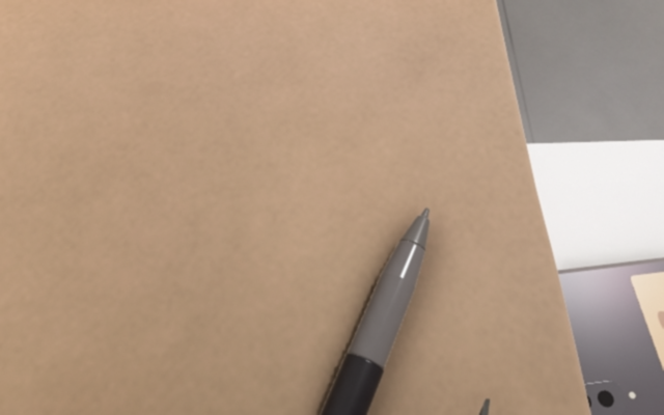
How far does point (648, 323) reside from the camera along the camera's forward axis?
0.859 feet

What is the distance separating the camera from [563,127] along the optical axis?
1.141 metres

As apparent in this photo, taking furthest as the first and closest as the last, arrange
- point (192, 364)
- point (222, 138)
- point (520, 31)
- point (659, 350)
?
point (520, 31), point (659, 350), point (222, 138), point (192, 364)

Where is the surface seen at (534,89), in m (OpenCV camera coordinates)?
(0.457, -0.266, 1.180)

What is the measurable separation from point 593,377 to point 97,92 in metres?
0.247

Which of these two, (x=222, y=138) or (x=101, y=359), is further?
(x=222, y=138)

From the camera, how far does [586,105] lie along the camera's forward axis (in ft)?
3.817

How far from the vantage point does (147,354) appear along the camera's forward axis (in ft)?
0.416

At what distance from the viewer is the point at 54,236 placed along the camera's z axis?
0.139 m

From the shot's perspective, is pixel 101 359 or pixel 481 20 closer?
pixel 101 359

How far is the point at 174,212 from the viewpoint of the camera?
0.142 m

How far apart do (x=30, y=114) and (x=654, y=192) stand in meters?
0.314

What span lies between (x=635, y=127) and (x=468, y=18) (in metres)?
1.157

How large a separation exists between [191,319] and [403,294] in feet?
0.173

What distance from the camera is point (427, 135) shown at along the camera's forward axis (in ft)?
0.497

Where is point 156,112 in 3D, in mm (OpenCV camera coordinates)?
(-52, -28, 155)

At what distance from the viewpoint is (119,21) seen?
6.65 inches

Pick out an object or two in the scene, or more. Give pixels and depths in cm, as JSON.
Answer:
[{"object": "black pen", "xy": [393, 289], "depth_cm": 12.5}]
